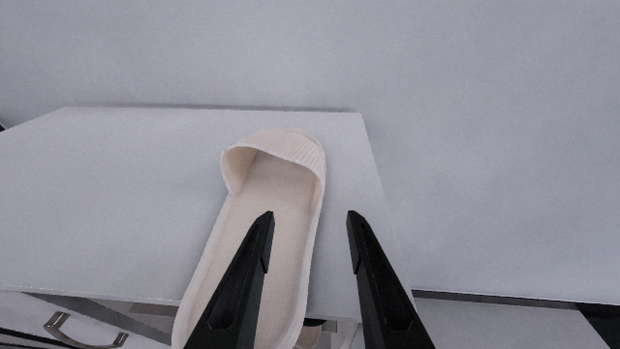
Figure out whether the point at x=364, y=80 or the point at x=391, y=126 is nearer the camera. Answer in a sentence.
Pretty sure it's the point at x=364, y=80.
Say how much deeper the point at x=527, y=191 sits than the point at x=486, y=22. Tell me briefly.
191mm, approximately.
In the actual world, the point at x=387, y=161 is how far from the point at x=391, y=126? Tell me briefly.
Somewhere around 85mm.
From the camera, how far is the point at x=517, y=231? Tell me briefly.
Approximately 558mm.
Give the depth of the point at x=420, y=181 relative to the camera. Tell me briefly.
Looks like 463mm.
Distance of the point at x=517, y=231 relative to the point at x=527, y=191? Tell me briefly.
About 178mm.
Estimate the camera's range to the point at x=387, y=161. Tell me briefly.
Looks like 431mm.
